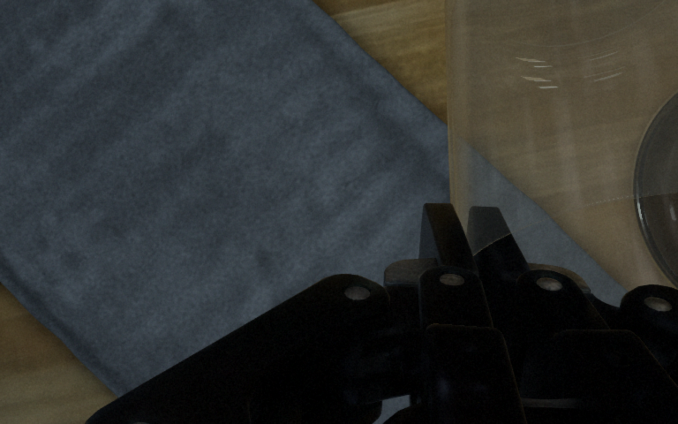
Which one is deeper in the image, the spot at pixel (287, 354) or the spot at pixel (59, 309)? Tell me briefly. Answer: Probably the spot at pixel (59, 309).
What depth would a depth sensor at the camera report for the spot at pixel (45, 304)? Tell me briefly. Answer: Its depth is about 298 mm.
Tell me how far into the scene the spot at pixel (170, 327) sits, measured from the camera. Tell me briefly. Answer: 297 mm or so.
